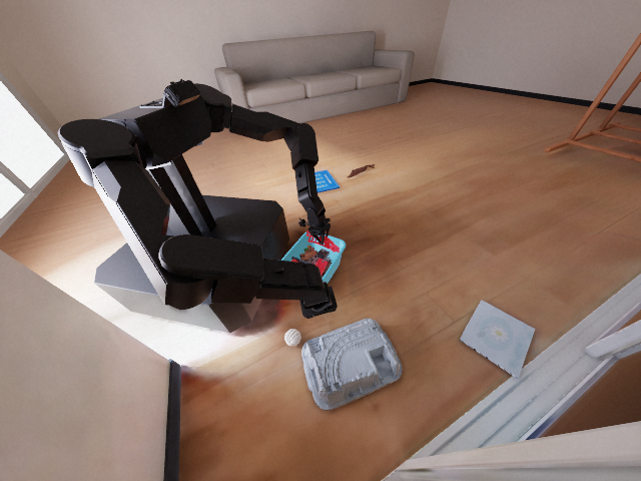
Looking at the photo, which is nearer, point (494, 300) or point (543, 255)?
point (494, 300)

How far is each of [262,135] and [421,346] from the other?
100.1cm

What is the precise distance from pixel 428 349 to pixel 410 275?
339 mm

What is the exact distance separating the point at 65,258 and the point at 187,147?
4.285ft

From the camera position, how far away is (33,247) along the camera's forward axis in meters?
1.369

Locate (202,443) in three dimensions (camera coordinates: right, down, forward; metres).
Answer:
(-0.351, 0.605, 0.658)

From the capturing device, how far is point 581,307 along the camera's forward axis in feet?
2.926

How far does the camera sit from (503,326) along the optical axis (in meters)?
0.845

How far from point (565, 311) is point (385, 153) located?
1651 millimetres

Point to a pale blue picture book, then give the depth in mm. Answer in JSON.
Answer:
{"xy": [495, 345], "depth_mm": 797}

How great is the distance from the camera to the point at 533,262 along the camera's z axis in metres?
1.067

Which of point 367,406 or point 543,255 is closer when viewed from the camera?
point 367,406

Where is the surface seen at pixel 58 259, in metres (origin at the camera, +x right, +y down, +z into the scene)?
(-1.518, 0.107, 1.277)

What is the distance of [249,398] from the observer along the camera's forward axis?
28.84 inches

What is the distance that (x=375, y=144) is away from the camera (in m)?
2.231

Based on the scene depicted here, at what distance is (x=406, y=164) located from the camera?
1876mm

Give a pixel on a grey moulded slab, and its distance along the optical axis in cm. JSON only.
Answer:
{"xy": [335, 376], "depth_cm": 69.8}

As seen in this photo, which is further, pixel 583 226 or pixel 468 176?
pixel 468 176

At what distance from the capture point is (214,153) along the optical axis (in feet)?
7.557
